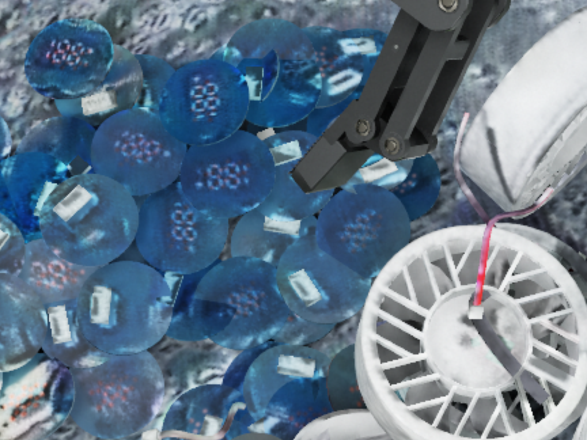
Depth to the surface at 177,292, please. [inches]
Approximately 24.8 inches.

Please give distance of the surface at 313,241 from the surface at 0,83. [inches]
Approximately 5.1 inches.

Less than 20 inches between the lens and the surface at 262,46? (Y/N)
N.

